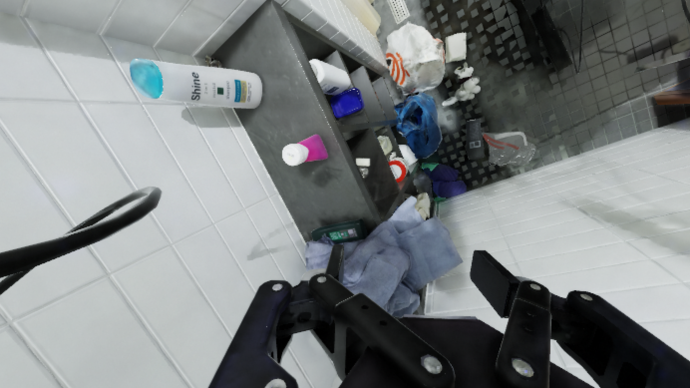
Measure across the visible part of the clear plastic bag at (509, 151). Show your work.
Actual size ≈ 15.2 cm
Edge pixels: (508, 131), (510, 163)
Apparent size = √((510 - 508)² + (163 - 131)²) = 32 px
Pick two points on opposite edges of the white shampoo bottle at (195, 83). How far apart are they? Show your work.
Actual size ≈ 6.2 cm
Edge pixels: (193, 103), (197, 65)
Apparent size = √((197 - 193)² + (103 - 65)²) = 38 px
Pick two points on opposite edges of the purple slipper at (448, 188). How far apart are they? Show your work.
Actual size ≈ 17.8 cm
Edge pixels: (433, 189), (466, 188)
Apparent size = √((466 - 433)² + (189 - 188)²) = 33 px
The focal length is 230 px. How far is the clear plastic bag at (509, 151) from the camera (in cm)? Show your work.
Distance from the camera = focal length × actual size / apparent size = 230 × 15.2 / 32 = 109.2 cm
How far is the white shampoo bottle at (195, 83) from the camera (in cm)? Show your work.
Distance from the camera = focal length × actual size / apparent size = 230 × 6.2 / 38 = 37.5 cm
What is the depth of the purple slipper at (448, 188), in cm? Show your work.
Distance from the camera = focal length × actual size / apparent size = 230 × 17.8 / 33 = 124.1 cm
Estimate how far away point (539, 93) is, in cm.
107.1
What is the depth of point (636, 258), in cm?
48.8
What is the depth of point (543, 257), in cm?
60.6
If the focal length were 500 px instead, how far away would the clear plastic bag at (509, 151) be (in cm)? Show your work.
Distance from the camera = focal length × actual size / apparent size = 500 × 15.2 / 32 = 237.5 cm
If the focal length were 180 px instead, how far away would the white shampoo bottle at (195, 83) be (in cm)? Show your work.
Distance from the camera = focal length × actual size / apparent size = 180 × 6.2 / 38 = 29.4 cm
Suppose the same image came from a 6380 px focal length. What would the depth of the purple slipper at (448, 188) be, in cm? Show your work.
Distance from the camera = focal length × actual size / apparent size = 6380 × 17.8 / 33 = 3441.3 cm
